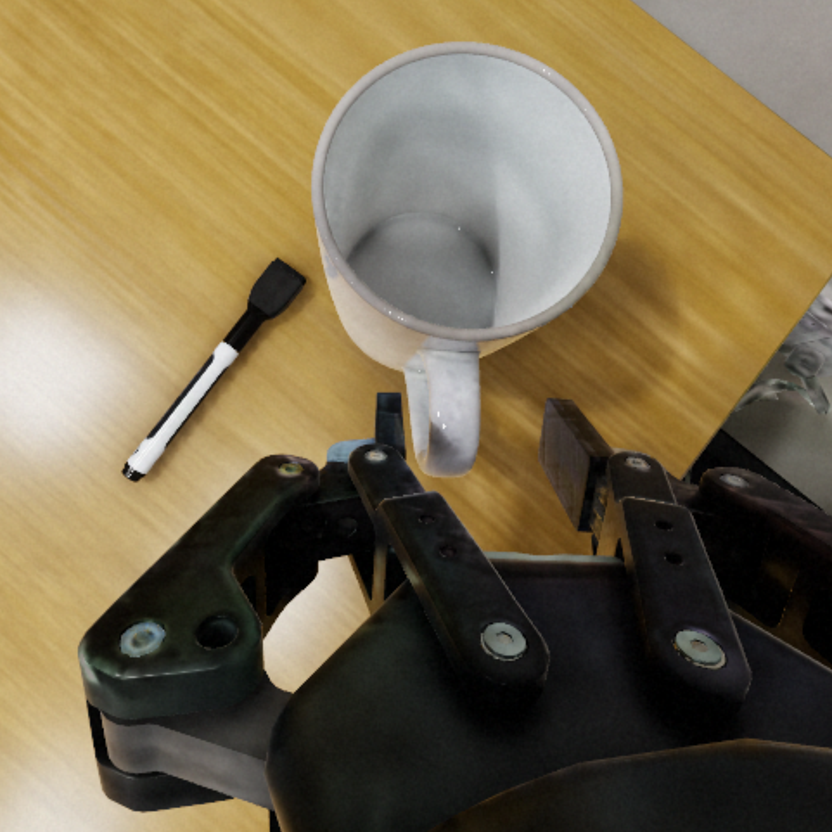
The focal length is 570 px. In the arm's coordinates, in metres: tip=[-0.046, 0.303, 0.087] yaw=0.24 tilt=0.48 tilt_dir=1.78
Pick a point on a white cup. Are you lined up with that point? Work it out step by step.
White cup: at (431, 156)
Spot straight below the gripper: (446, 424)
Gap right in the image: about -0.008 m
Gap up in the image: about 0.106 m
Image right, in the arm's axes = (cos(yaw), sin(yaw)) = (cos(0.24), sin(0.24)) = (0.971, 0.238)
Image up, in the arm's axes = (-sin(yaw), cos(yaw)) = (-0.238, 0.971)
Move = gap right * image right + gap up * image up = -0.008 * (0.971, 0.238) + 0.106 * (-0.238, 0.971) = (-0.033, 0.101) m
Goal = tip + move = (-0.046, 0.303) + (-0.033, 0.101) = (-0.079, 0.404) m
Distance to move = sqrt((-0.033)^2 + 0.101^2) = 0.106 m
Lined up (within 0.02 m)? 0.106 >= 0.02, so no
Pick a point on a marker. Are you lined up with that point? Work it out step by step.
Marker: at (142, 457)
Spot straight below the gripper: (446, 424)
Gap right in the image: about -0.130 m
Gap up in the image: about -0.018 m
Image right, in the arm's axes = (cos(yaw), sin(yaw)) = (cos(0.24), sin(0.24)) = (0.971, 0.238)
Image up, in the arm's axes = (-sin(yaw), cos(yaw)) = (-0.238, 0.971)
Move = gap right * image right + gap up * image up = -0.130 * (0.971, 0.238) + (-0.018) * (-0.238, 0.971) = (-0.122, -0.048) m
Goal = tip + move = (-0.046, 0.303) + (-0.122, -0.048) = (-0.168, 0.255) m
Distance to move = sqrt((-0.122)^2 + (-0.048)^2) = 0.131 m
Lined up (within 0.02 m)? 0.131 >= 0.02, so no
